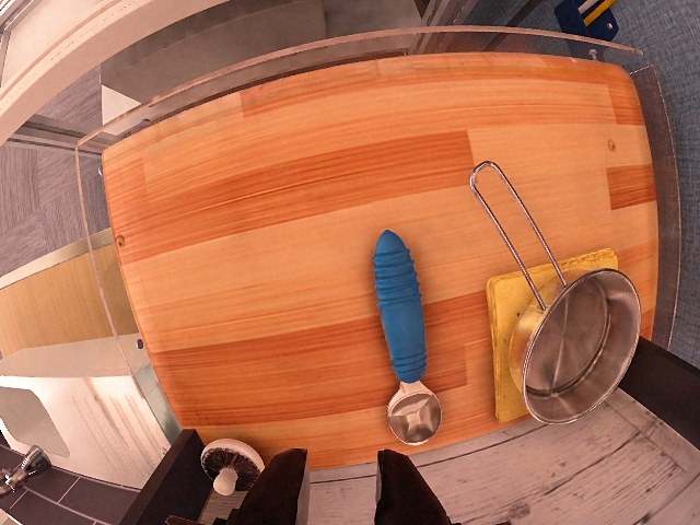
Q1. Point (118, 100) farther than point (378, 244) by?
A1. 30 centimetres

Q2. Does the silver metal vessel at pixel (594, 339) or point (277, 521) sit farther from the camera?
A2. the silver metal vessel at pixel (594, 339)

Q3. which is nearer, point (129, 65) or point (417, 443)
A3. point (417, 443)

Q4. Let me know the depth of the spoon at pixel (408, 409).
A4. 18 centimetres

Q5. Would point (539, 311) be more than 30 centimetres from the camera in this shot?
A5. no

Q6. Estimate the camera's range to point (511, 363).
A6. 16 centimetres

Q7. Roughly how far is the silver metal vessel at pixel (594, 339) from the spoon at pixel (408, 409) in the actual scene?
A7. 14 centimetres

